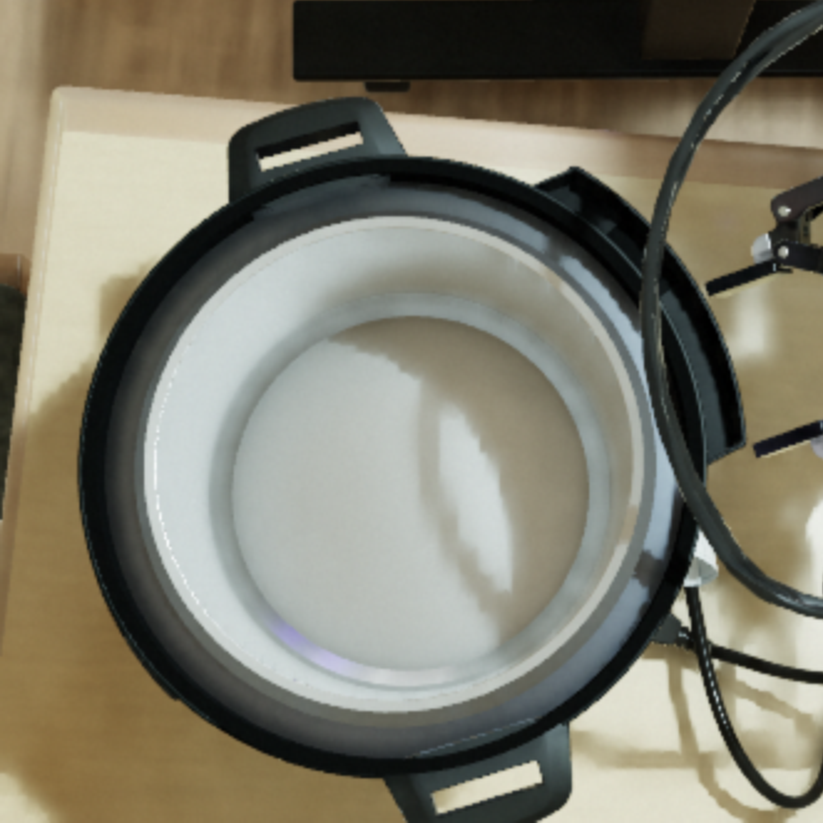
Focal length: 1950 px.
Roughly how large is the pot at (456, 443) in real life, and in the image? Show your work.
Actual size ~ 22.0 cm
Opposite edges: (144, 463), (643, 463)
Apparent size = 643 - 144 = 499 px
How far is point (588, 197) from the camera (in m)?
0.89
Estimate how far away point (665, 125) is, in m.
1.87
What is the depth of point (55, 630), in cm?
104.9
